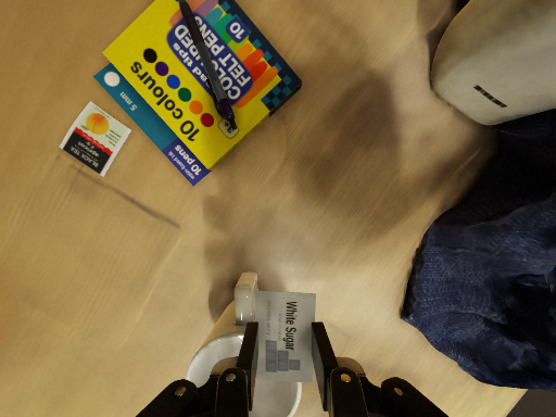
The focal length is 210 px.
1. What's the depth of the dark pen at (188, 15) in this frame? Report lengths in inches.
8.2 in
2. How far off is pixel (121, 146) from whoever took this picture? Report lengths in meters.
0.240 m
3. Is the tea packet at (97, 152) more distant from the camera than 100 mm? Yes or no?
yes
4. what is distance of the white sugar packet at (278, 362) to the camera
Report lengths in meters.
0.132 m
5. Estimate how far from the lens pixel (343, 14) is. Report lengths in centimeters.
23.6 cm
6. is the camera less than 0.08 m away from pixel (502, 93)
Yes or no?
no
